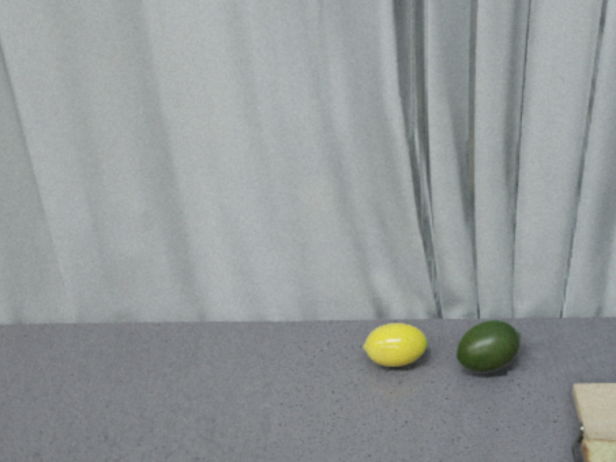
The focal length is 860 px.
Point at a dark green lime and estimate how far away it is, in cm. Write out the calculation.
Location: (481, 356)
Endpoints: (466, 369), (510, 324)
Size in pixels = √((510 - 466)² + (369 - 324)²) = 63 px
True size ≈ 8.2 cm
Distance = focal length × true size / size in pixels = 860 × 8.2 / 63 = 111.9 cm
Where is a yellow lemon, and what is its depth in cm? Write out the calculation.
Location: (412, 341)
Endpoints: (363, 344), (427, 344)
Size in pixels = 427 - 363 = 64 px
True size ≈ 8.4 cm
Distance = focal length × true size / size in pixels = 860 × 8.4 / 64 = 112.9 cm
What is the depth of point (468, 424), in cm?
105.7
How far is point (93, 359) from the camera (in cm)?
114.5
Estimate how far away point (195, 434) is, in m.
1.04
